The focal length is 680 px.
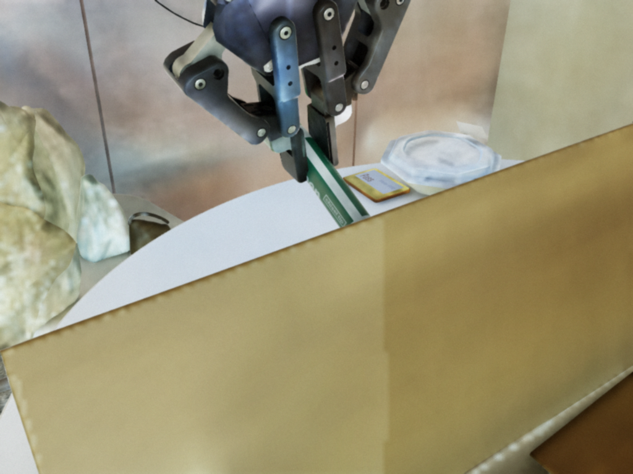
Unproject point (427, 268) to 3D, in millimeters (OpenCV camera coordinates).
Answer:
(60, 17, 369)

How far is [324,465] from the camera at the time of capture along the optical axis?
0.351 m

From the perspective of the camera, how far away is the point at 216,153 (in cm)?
211.3

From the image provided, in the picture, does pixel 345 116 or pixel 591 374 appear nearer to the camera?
pixel 345 116

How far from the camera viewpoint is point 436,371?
0.385 metres

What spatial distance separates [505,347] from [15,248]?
37.08 inches

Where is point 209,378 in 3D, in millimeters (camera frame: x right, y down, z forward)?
(-48, 64, 305)

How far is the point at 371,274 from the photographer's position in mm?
348

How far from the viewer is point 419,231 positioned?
0.362 metres

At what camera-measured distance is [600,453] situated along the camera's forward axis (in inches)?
17.90

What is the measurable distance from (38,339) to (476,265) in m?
0.238

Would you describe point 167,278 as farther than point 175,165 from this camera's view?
No

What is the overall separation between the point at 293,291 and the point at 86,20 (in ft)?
5.246

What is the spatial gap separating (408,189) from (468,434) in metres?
0.869

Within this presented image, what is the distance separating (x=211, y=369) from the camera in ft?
1.001

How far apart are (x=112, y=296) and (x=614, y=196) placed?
733 millimetres

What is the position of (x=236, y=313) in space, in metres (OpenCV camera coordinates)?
(-0.036, 0.035, 0.308)

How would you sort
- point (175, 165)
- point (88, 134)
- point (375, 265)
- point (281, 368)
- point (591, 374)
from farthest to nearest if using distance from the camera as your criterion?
1. point (175, 165)
2. point (88, 134)
3. point (591, 374)
4. point (375, 265)
5. point (281, 368)

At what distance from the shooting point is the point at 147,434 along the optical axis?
293mm

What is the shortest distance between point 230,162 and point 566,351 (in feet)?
5.883

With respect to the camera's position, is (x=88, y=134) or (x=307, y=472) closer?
(x=307, y=472)

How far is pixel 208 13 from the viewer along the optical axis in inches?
12.43

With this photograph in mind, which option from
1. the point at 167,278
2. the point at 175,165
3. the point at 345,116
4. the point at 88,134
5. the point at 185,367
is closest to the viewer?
the point at 185,367
